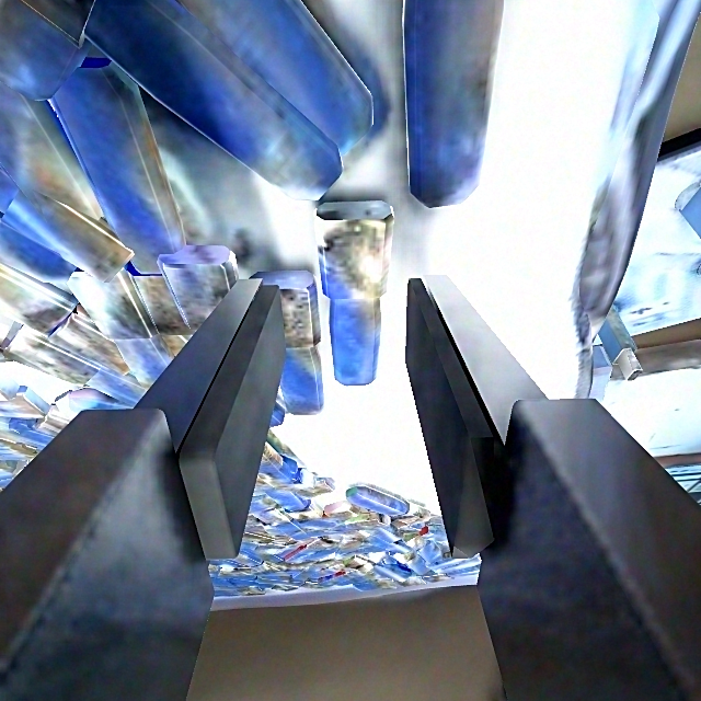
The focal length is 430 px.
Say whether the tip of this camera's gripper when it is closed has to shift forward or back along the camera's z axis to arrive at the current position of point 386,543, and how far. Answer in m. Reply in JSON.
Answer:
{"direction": "forward", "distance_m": 0.160}

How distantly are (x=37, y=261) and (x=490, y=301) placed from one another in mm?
89

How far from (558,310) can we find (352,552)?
8.02 inches

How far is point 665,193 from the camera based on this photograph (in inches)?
8.93

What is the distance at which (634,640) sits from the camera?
2.0cm

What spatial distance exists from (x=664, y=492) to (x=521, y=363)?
0.096 meters

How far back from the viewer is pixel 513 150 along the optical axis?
0.069 metres

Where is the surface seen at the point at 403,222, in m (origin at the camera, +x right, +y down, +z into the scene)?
(0.010, -0.023, 0.079)

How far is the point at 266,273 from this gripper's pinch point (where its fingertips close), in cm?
2.0

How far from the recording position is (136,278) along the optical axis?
8.1 centimetres

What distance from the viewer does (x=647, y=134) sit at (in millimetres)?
76

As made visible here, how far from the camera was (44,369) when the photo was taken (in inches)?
4.11

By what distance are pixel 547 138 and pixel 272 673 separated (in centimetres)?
37.7

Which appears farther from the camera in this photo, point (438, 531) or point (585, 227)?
point (438, 531)

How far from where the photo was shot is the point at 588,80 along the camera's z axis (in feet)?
0.205

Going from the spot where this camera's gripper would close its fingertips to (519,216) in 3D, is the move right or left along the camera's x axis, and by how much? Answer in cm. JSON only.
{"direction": "right", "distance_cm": 3.2}

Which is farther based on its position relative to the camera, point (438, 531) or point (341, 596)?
point (341, 596)

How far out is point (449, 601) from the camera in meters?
0.310

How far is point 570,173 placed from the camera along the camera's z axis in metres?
0.074

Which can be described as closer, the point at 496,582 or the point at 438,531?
the point at 496,582

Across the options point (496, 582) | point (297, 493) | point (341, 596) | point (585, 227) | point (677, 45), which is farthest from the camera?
point (341, 596)

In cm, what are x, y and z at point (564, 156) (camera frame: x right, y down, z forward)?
(3.5, -3.2, 7.1)

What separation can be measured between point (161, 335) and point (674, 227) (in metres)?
0.278

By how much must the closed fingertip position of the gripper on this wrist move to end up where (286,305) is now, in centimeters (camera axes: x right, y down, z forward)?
(-1.2, -0.4, 0.9)

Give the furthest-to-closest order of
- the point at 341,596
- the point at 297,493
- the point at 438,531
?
the point at 341,596, the point at 438,531, the point at 297,493

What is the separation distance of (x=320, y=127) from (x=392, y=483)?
0.511ft

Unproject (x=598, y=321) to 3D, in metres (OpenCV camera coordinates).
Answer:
(0.066, -0.008, 0.114)
